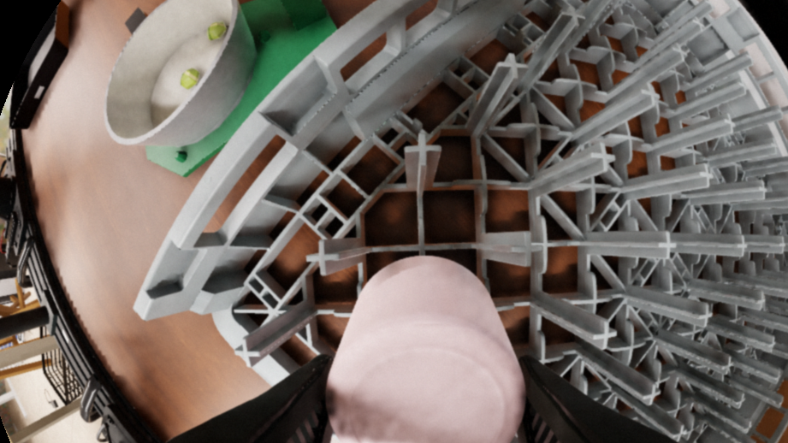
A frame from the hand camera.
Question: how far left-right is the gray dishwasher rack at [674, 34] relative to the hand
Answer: 17.4 cm to the right

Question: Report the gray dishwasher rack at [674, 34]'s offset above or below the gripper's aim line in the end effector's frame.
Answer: 16.7 cm up

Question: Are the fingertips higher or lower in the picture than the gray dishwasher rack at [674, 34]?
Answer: lower

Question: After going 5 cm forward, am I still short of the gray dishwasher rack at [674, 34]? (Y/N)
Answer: Y

